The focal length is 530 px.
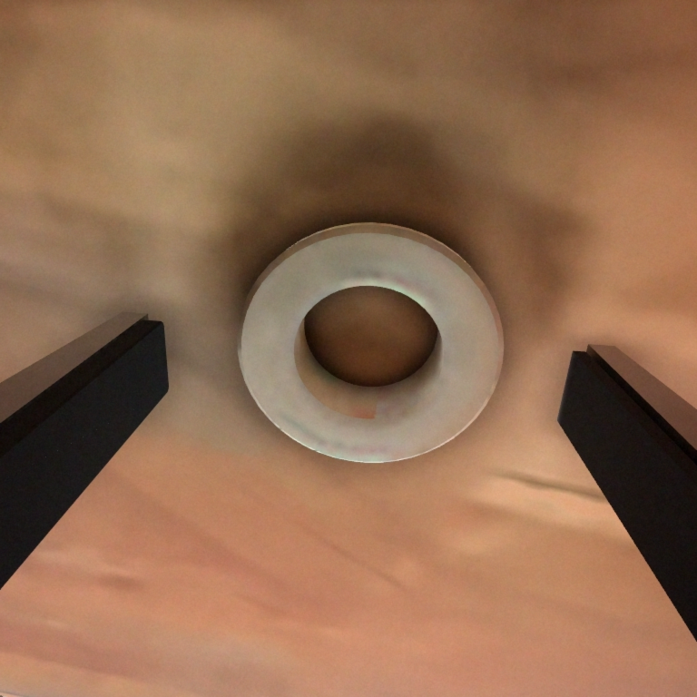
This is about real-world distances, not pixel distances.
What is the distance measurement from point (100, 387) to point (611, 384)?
0.065 meters

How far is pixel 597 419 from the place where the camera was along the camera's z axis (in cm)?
7.0

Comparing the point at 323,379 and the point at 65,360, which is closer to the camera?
the point at 65,360

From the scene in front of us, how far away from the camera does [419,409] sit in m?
0.085

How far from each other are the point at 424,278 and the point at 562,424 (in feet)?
0.106

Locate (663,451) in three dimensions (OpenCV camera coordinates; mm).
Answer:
(32, 11, 54)

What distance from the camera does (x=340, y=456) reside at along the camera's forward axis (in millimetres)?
90

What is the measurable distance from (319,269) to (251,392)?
2.4 centimetres

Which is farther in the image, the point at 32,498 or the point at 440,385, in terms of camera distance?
the point at 440,385

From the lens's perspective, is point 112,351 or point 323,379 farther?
point 323,379

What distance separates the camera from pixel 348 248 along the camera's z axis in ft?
0.240

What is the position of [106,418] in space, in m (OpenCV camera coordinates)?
(-0.030, 0.009, 0.066)

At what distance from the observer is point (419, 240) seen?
0.072 m

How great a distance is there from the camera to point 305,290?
3.01 inches

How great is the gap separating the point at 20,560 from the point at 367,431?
5.0cm

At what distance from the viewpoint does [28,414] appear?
0.054 meters

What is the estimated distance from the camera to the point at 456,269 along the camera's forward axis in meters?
0.073
